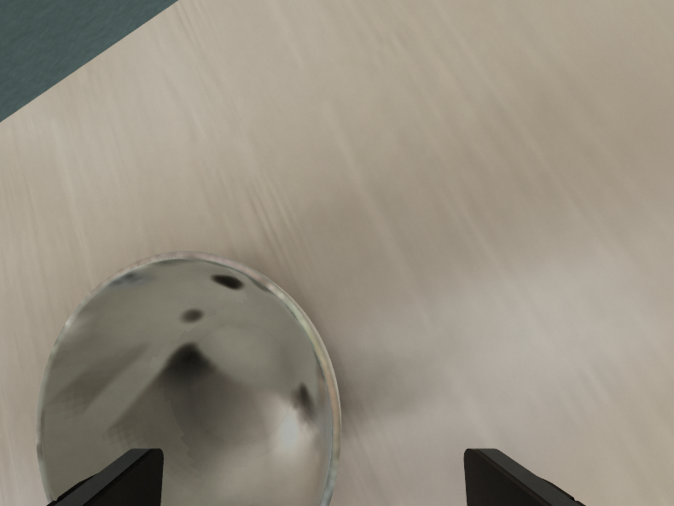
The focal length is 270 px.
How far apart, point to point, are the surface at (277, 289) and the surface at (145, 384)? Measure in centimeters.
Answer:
10.0 centimeters
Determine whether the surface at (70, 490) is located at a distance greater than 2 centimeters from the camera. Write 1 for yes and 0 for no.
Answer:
1
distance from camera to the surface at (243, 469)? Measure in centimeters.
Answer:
11.1 centimeters
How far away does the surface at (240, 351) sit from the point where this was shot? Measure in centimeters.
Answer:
13.5 centimeters
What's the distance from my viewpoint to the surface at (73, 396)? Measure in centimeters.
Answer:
9.4 centimeters
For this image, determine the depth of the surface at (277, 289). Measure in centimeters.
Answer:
8.8 centimeters
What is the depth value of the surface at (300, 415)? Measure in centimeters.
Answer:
11.7 centimeters
